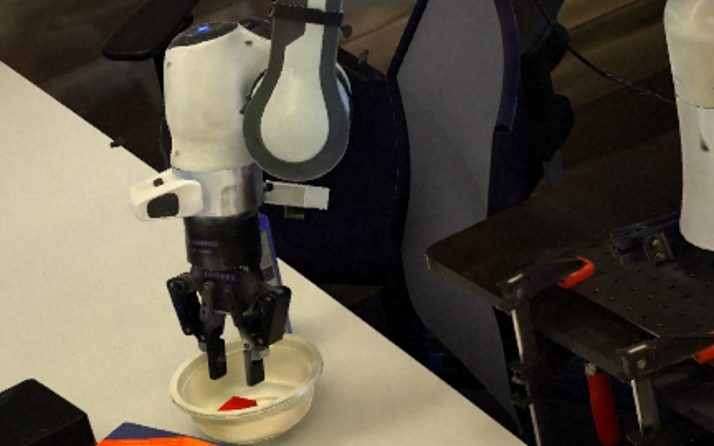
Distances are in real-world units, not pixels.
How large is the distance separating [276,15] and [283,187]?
245 millimetres

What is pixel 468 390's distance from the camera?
4819 millimetres

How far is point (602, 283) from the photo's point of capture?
3.14 meters

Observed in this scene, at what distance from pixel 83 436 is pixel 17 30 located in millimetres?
1482

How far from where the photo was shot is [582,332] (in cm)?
308.8

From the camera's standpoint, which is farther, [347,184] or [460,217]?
[347,184]

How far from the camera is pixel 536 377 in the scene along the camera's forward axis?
10.328 feet

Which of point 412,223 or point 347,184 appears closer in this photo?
point 412,223

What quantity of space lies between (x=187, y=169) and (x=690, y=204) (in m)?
0.49

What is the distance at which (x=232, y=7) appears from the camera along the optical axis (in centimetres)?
484.0

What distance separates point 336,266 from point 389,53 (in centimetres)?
83.6

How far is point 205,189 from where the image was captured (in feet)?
10.53

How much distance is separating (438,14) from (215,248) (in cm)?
68.7

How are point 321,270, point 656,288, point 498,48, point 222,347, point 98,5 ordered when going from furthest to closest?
point 98,5 → point 321,270 → point 498,48 → point 222,347 → point 656,288

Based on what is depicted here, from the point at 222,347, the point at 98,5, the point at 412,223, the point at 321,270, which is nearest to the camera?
the point at 222,347

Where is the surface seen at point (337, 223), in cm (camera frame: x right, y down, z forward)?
(-2.4, 0.1, 427.7)

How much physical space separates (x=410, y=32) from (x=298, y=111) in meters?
0.78

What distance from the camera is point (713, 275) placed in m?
3.11

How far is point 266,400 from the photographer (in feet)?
11.07

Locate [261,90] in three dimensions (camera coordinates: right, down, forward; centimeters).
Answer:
(-8.8, -12.4, 311.2)

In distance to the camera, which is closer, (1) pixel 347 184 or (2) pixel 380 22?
(1) pixel 347 184

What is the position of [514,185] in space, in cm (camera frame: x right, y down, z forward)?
(20.3, -4.8, 430.9)

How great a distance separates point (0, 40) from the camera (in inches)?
183.83
